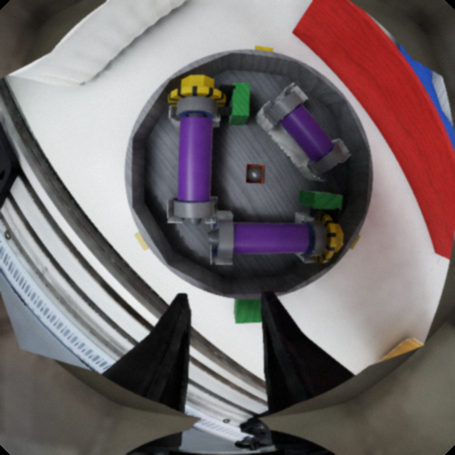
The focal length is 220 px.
Input: Tell me the along-axis distance from the gripper's tips to the short purple cylinder at (311, 142).
(1) 107mm (2) 22mm (3) 49mm
Output: 3
Input: Tell me the along-axis distance from the gripper's tips to the yellow knob at (192, 84).
(1) 55mm (2) 81mm
Output: 1
Input: Tell me the along-axis distance from the gripper's tips to the purple cylinder at (193, 186).
(1) 35mm (2) 109mm (3) 192mm (4) 62mm
Output: 1
Input: Tell me the along-axis distance from the gripper's tips to the spot at (210, 18).
(1) 236mm (2) 70mm (3) 434mm (4) 129mm
Output: 4
